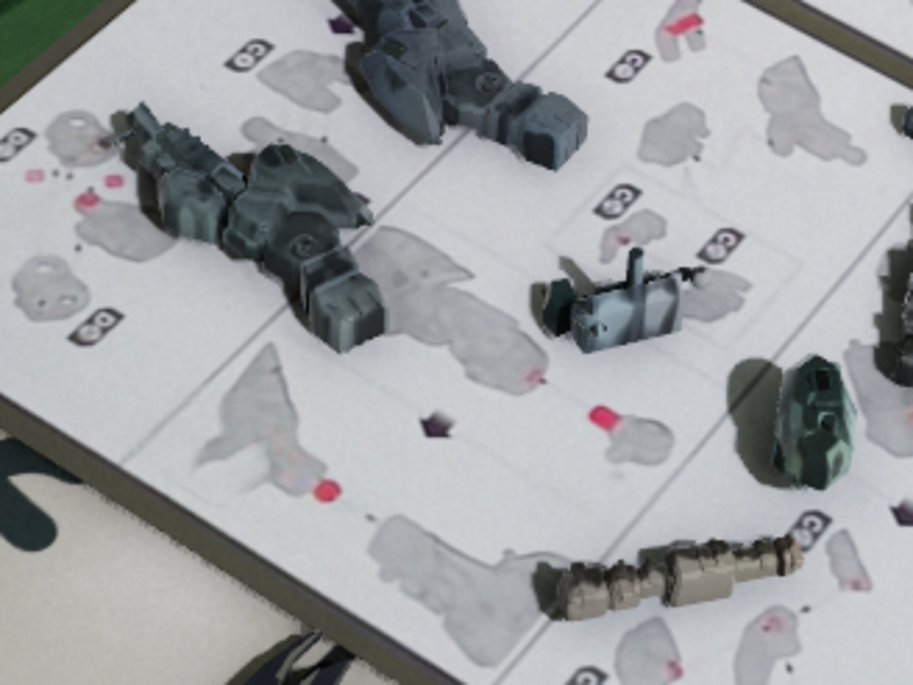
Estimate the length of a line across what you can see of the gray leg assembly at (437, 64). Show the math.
Physical span ≈ 2.4 cm
Opposite edges: (392, 114), (470, 30)
Apparent span = √((470 − 392)² + (114 − 30)²) = 115 px
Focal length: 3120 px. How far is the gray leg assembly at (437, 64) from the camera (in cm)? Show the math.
Distance = focal length × physical span / apparent span = 3120 × 2.4 / 115 = 65.1 cm
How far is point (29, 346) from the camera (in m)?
0.59
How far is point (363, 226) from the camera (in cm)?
62.2
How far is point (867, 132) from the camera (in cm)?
65.2
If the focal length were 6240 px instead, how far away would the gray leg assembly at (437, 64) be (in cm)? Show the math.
Distance = focal length × physical span / apparent span = 6240 × 2.4 / 115 = 130.2 cm
